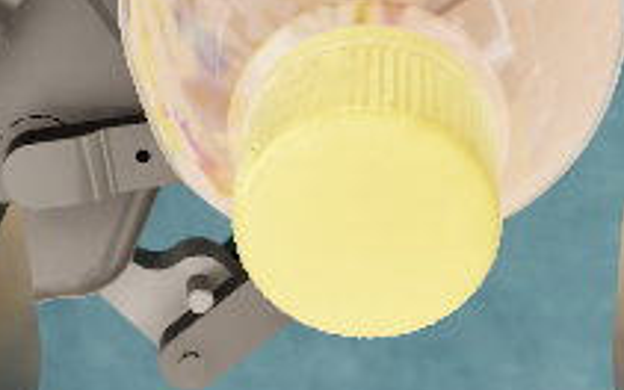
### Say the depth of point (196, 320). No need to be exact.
I'd estimate 30 cm.

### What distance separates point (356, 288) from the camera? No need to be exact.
Somewhere near 17 cm.

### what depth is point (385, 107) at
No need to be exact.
Estimated at 16 cm.

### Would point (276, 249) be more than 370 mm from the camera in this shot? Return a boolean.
false

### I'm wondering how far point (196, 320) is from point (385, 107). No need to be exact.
About 15 cm.

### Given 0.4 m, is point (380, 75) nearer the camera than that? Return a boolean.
true

